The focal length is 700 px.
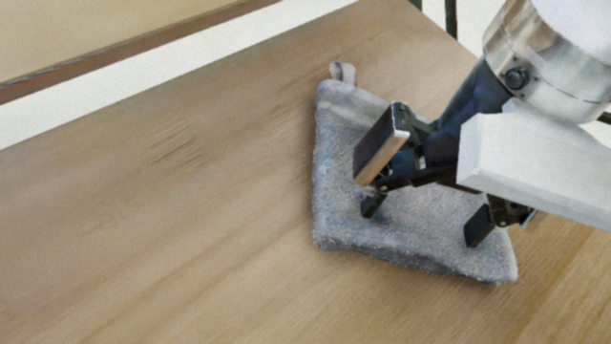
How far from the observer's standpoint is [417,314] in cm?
51.9

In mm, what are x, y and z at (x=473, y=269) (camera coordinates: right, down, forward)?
(130, 76, 543)

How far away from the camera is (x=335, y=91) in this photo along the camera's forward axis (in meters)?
0.61

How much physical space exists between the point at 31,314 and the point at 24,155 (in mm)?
123

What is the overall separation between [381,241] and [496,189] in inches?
6.19

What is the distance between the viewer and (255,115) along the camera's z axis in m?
0.59

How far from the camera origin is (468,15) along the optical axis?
7.885 feet

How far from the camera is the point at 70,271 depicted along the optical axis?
43.6cm

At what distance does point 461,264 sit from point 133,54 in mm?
292

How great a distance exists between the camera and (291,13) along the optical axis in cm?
200.3

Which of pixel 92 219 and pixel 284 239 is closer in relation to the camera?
pixel 92 219

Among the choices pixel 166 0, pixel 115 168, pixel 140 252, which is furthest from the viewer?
pixel 115 168

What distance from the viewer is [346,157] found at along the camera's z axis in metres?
0.56

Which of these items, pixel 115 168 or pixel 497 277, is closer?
pixel 115 168

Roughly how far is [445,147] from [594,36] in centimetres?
13.2

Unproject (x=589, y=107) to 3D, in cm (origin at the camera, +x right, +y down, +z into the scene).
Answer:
(16.5, -3.7, 40.7)

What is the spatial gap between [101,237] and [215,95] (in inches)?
7.06

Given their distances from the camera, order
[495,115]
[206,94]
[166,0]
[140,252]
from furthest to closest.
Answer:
[206,94]
[140,252]
[166,0]
[495,115]

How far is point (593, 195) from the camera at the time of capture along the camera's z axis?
38.4 centimetres

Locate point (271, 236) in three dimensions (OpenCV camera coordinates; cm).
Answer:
(-2.5, 4.7, 51.5)

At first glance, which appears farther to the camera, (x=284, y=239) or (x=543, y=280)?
(x=543, y=280)

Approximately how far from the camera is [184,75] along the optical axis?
59.3cm

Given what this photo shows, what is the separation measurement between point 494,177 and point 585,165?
61mm
